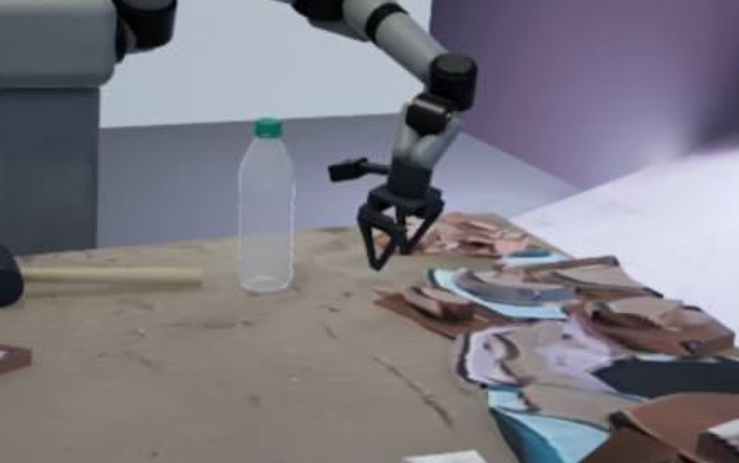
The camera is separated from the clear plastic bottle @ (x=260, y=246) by 6.5 ft.
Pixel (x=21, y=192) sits 7.1 ft from the camera.
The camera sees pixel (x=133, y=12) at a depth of 7.0 ft.
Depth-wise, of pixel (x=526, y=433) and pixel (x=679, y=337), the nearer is pixel (x=526, y=433).
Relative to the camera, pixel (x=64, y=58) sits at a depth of 6.9 ft.
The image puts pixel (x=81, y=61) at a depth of 6.9 ft.
